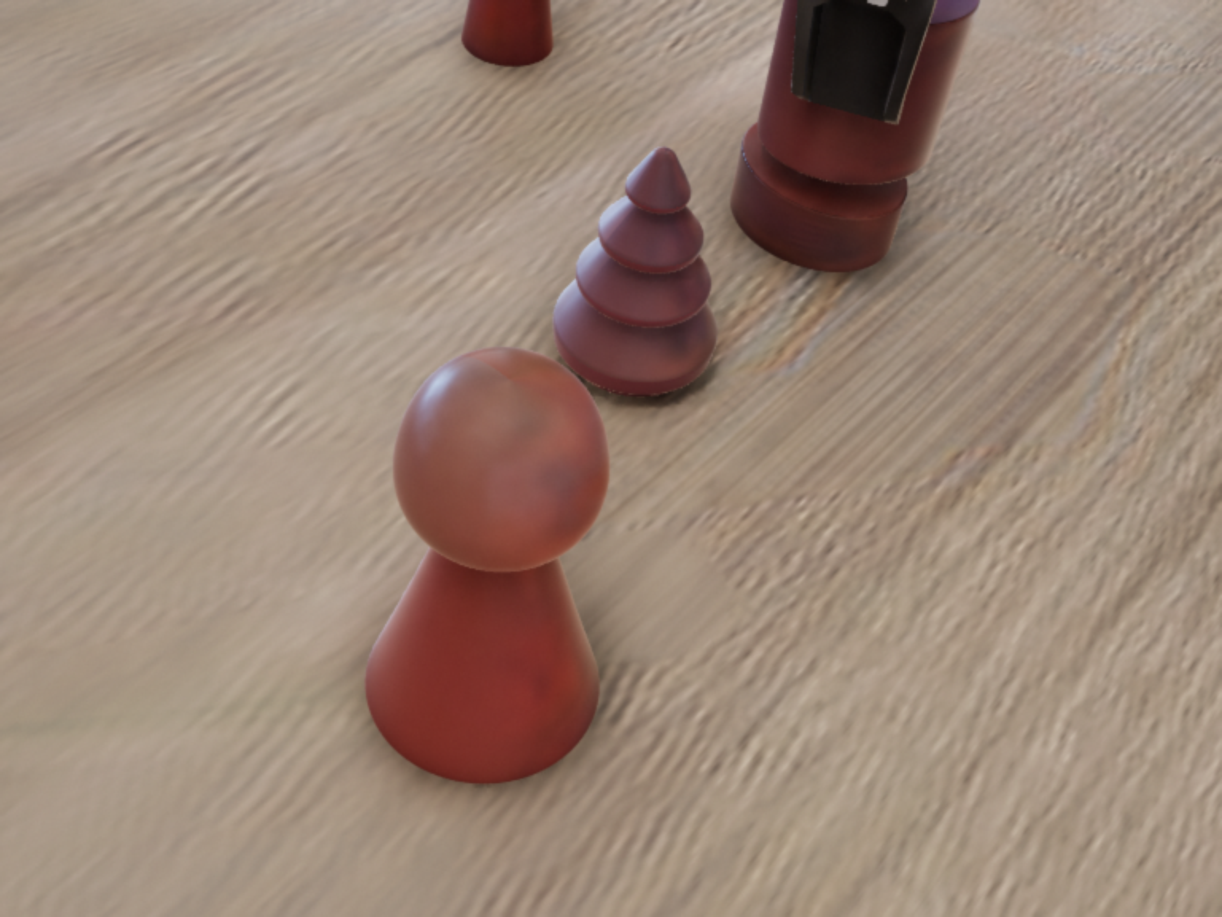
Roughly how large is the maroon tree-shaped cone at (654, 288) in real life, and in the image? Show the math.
Actual span ≈ 4.0 cm
Edge pixels: (603, 389), (693, 214)
Apparent span = √((693 - 603)² + (389 - 214)²) = 197 px
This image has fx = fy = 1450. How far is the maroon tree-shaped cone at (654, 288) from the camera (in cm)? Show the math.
Depth = focal length · actual span / apparent span = 1450 · 4.0 / 197 = 29.4 cm
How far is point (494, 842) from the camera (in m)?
0.23
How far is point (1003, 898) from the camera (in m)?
0.23
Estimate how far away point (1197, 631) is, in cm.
27.4
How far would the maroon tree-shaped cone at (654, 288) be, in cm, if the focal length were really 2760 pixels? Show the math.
Depth = focal length · actual span / apparent span = 2760 · 4.0 / 197 = 56.0 cm
